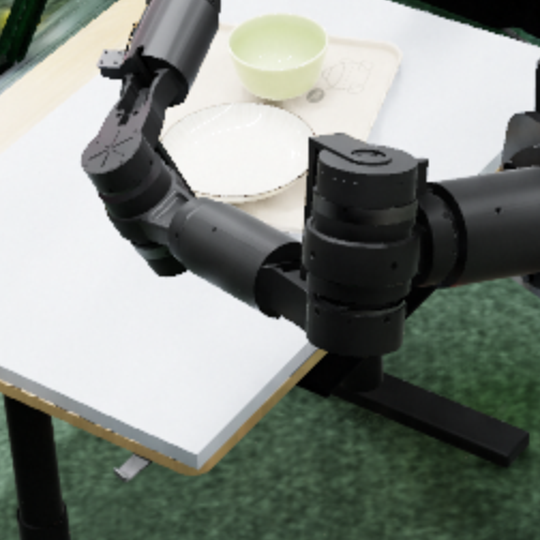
[request] the green ceramic bowl how wide
[reply] The green ceramic bowl: about 0.11 m.
